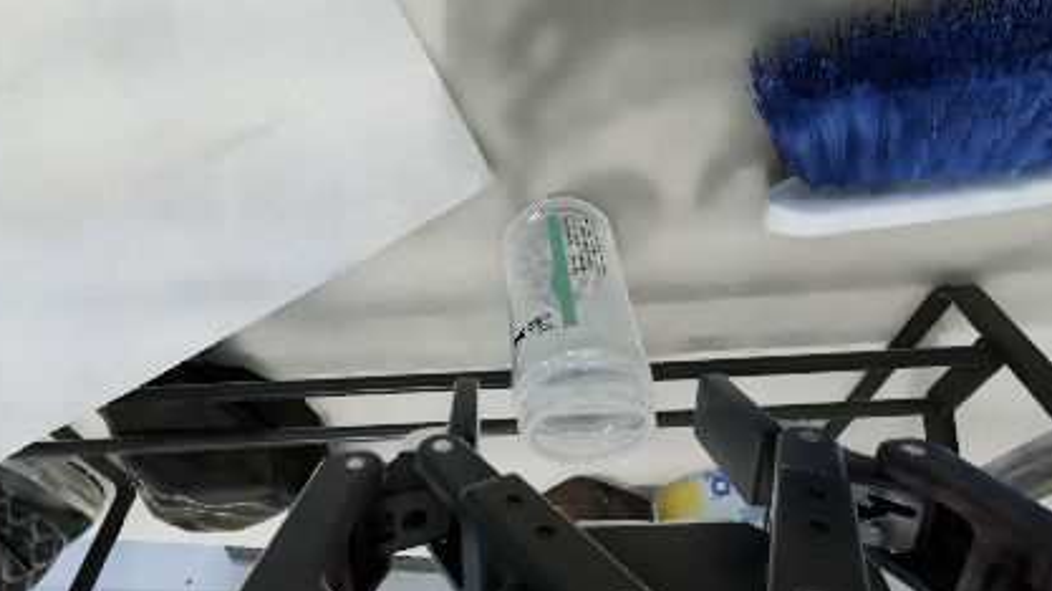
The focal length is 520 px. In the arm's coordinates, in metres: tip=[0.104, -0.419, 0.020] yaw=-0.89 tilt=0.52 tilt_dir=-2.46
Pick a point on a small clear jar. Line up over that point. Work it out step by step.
Small clear jar: pixel (558, 251)
Spot straight below the gripper: (557, 243)
Offset right in the image ~ -0.004 m
Offset up in the image ~ 0.016 m
Image right, in the arm's axes = (cos(yaw), sin(yaw)) = (cos(-0.89), sin(-0.89)) = (0.629, -0.777)
Image up, in the arm's axes = (-sin(yaw), cos(yaw)) = (0.777, 0.629)
Move = offset right * image right + offset up * image up = -0.004 * (0.629, -0.777) + 0.016 * (0.777, 0.629) = (0.010, 0.013) m
New position = tip + move = (0.104, -0.419) + (0.010, 0.013) = (0.114, -0.406) m
Length of the move = sqrt(0.010**2 + 0.013**2) = 0.016 m
Lined up before the move (within 0.02 m)? 0.016 < 0.02, so yes
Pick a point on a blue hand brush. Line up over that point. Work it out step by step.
Blue hand brush: pixel (911, 114)
Spot straight below the gripper: (557, 243)
Offset right in the image ~ 0.097 m
Offset up in the image ~ 0.066 m
Image right, in the arm's axes = (cos(yaw), sin(yaw)) = (cos(-0.89), sin(-0.89)) = (0.629, -0.777)
Image up, in the arm's axes = (-sin(yaw), cos(yaw)) = (0.777, 0.629)
Move = offset right * image right + offset up * image up = 0.097 * (0.629, -0.777) + 0.066 * (0.777, 0.629) = (0.112, -0.034) m
New position = tip + move = (0.104, -0.419) + (0.112, -0.034) = (0.216, -0.453) m
Length of the move = sqrt(0.112**2 + (-0.034)**2) = 0.117 m
Lined up before the move (within 0.02 m)? 0.117 >= 0.02, so no
